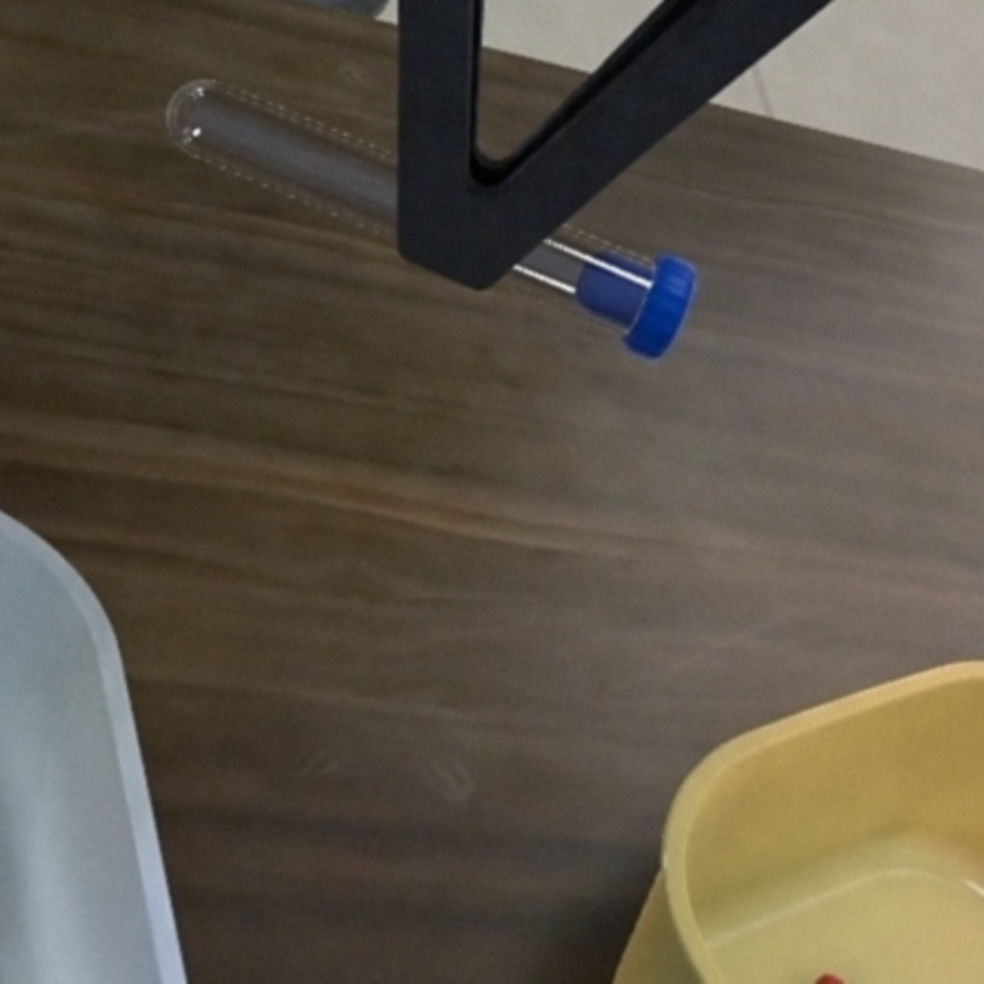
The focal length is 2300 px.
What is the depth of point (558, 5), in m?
2.28
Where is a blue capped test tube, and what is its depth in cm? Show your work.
Position in the image: (280, 147)
Edge pixels: (274, 188), (304, 118)
Size in pixels = √((304 − 274)² + (188 − 118)²) = 76 px
Actual size ≈ 1.1 cm
Distance = focal length × actual size / size in pixels = 2300 × 1.1 / 76 = 33.3 cm
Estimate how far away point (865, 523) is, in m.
0.70
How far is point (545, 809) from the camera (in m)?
0.56
